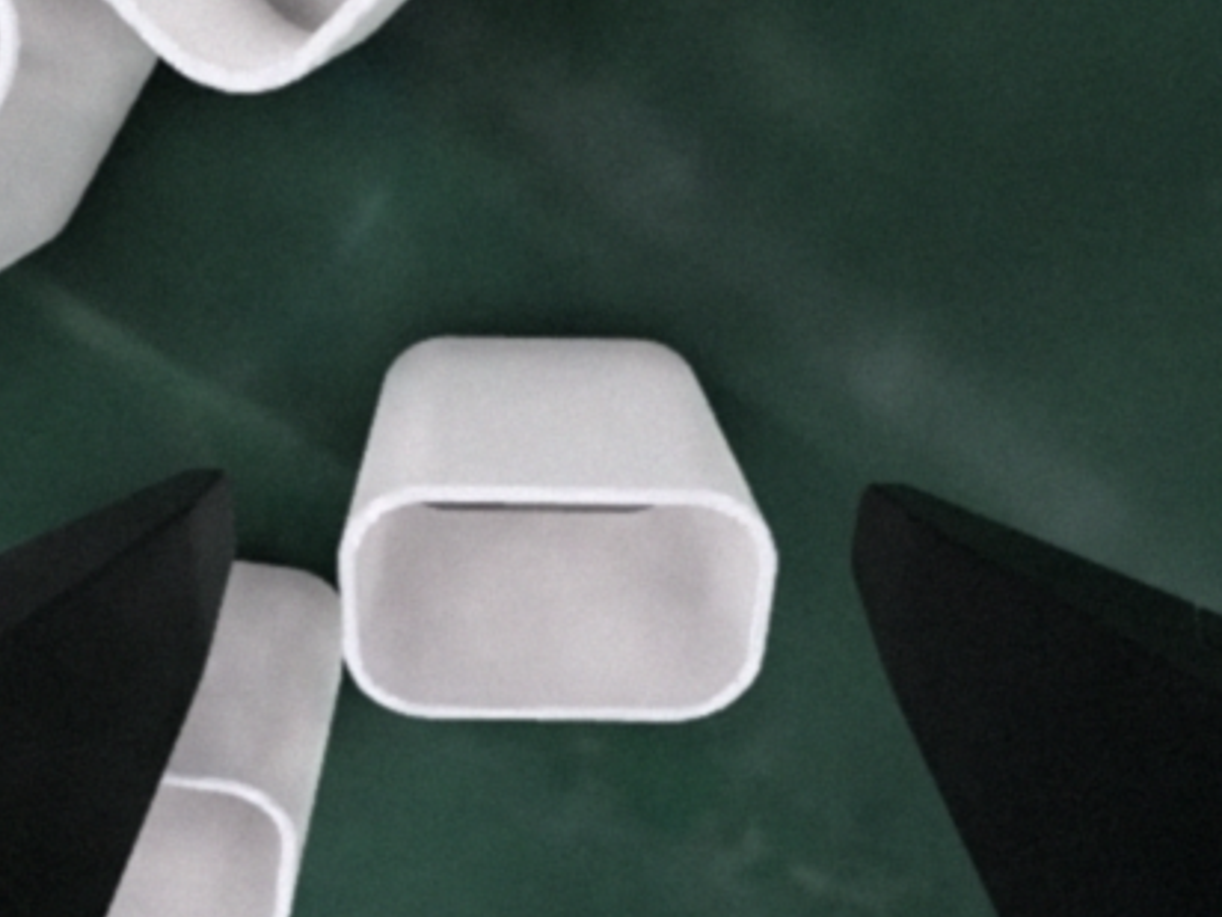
[request] In the real world, how wide is the white plastic housing at 514,526? Answer in millimetres. Leave out the unit.
[reply] 40
[request] please estimate depth for the white plastic housing at 514,526
Answer in millimetres. Leave out the unit.
[reply] 137
